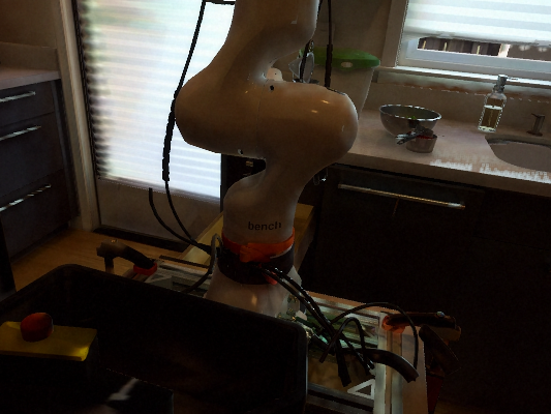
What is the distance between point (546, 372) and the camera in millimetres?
1288

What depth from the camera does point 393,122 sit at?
4.284 feet

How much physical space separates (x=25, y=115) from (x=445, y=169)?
184.2 centimetres

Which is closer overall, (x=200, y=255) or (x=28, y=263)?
(x=200, y=255)

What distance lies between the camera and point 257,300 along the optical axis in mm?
612

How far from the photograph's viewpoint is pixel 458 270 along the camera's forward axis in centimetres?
118.4

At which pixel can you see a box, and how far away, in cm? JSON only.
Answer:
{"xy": [51, 363], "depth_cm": 43.9}

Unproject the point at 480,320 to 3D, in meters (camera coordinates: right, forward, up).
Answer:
(0.627, 1.282, -0.347)

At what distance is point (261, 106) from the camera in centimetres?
53.5

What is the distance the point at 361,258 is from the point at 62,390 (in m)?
0.943

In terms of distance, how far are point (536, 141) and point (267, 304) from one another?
4.350ft

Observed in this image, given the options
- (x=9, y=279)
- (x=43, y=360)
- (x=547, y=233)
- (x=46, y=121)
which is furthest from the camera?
(x=46, y=121)

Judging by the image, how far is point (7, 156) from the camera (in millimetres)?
1893

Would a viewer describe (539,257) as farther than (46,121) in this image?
No

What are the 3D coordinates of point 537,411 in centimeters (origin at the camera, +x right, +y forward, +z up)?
(84.6, 135.3, -66.0)

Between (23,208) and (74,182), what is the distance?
369 mm

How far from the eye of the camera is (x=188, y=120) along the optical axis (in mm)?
557

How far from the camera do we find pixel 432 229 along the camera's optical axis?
1.158 metres
